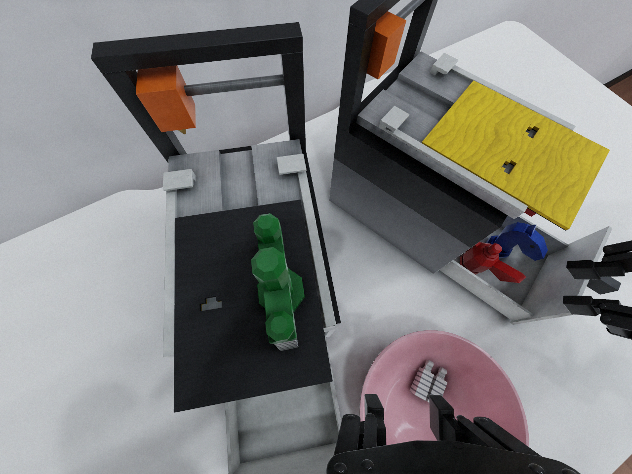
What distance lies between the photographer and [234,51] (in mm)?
180

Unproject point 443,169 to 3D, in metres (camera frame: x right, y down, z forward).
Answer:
(0.108, -0.058, 0.250)

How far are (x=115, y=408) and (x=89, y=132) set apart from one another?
31.4 cm

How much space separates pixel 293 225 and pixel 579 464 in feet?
1.30

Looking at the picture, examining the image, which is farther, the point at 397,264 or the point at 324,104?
the point at 324,104

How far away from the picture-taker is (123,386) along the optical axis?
13.08 inches

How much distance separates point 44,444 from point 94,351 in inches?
3.76

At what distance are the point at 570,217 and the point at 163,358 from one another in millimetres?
424

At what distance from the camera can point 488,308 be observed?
0.37 metres

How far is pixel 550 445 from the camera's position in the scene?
31.6cm

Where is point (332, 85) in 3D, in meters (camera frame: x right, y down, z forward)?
(0.027, -0.251, 0.484)

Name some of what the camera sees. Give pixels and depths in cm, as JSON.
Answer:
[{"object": "cactus", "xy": [273, 289], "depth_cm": 15.5}, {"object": "support", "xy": [419, 384], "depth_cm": 31.2}]

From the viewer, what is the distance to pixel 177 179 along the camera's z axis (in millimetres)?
228

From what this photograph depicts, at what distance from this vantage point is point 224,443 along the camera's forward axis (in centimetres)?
31.3

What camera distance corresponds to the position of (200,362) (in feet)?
0.60

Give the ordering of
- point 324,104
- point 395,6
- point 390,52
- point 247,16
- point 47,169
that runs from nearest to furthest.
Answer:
point 390,52 → point 247,16 → point 47,169 → point 395,6 → point 324,104

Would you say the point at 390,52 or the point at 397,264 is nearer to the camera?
the point at 390,52

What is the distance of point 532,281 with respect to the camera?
0.37 metres
